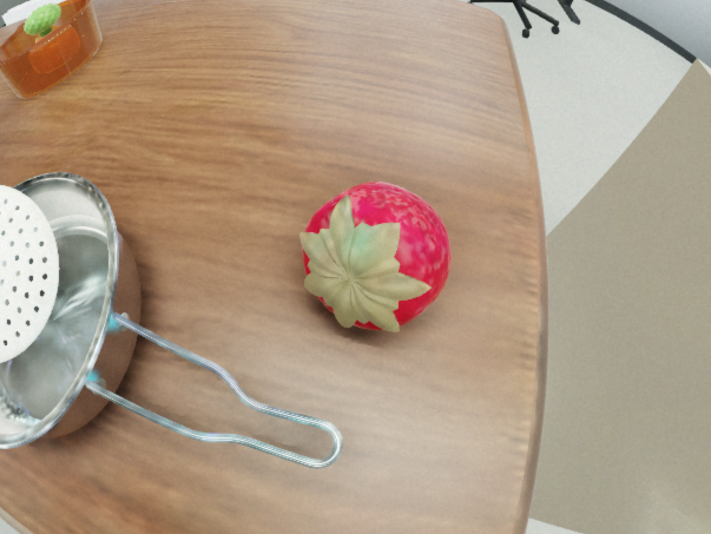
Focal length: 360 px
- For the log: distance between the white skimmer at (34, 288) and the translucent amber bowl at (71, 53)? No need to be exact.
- 18 cm
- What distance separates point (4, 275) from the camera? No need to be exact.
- 8 cm
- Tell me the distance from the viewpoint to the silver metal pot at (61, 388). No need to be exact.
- 9 cm
